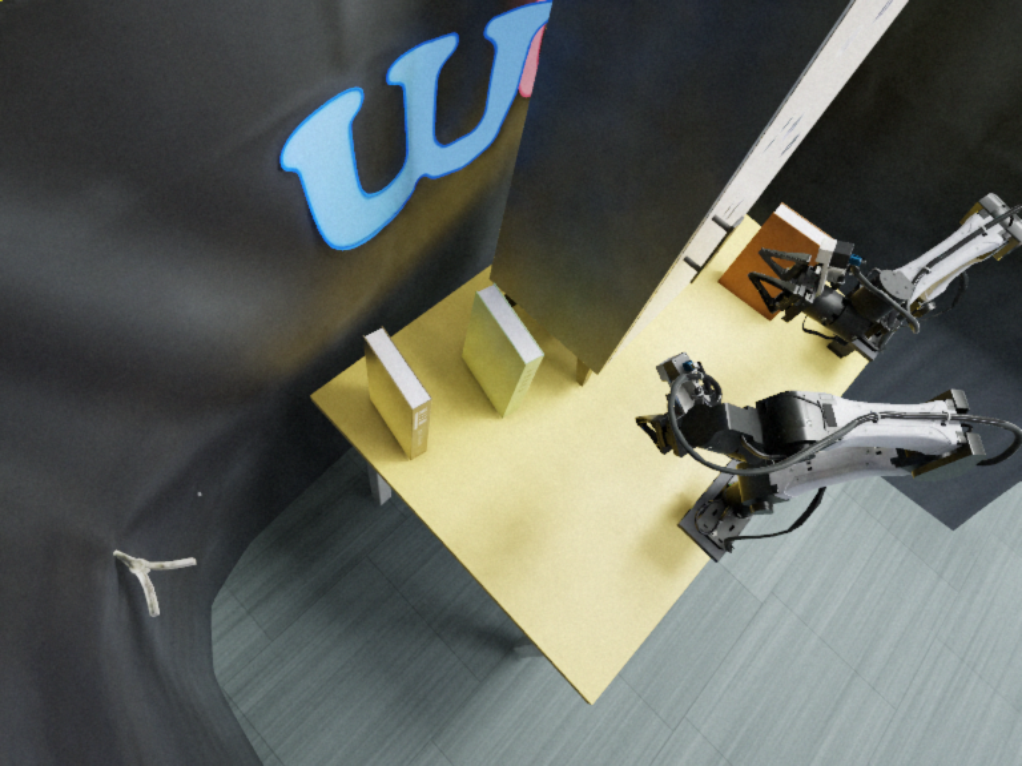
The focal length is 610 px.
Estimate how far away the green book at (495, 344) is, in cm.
120.7
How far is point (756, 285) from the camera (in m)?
1.026
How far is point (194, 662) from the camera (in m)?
1.469
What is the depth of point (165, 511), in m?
1.077
